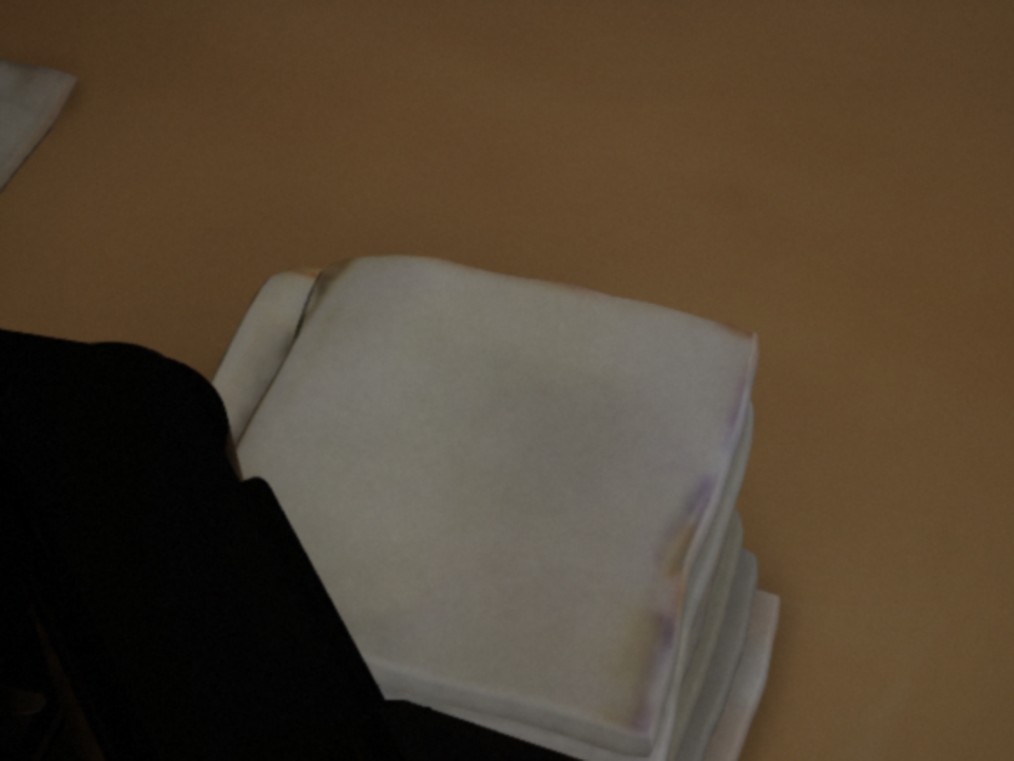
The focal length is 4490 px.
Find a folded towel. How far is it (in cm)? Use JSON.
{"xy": [552, 411], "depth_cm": 135.9}
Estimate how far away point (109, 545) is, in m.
0.94
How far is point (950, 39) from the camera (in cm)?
162.5
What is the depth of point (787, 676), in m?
1.40
